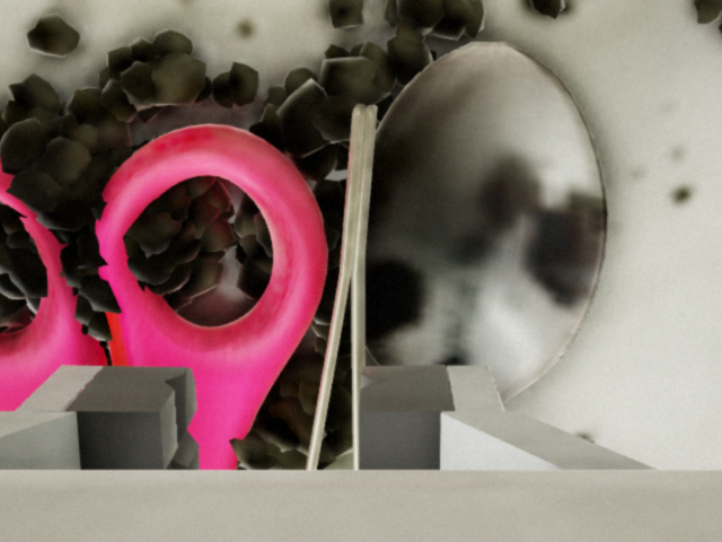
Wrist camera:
Query: What distance is the pink handled scissors at (226, 355) from the camera at?
Result: ~13.0 centimeters
Query: How much extra distance from the camera does pixel (336, 468) have compared with the tweezers at (353, 252)?
Result: ~2.5 centimeters
Query: At what distance from the camera does pixel (305, 403) appear?
Result: ~13.6 centimeters
Query: Which is closest to the camera between pixel (547, 455) and pixel (450, 232)?
Result: Pixel (547, 455)
Query: Say the depth of pixel (235, 404).
Result: ~13.2 centimeters
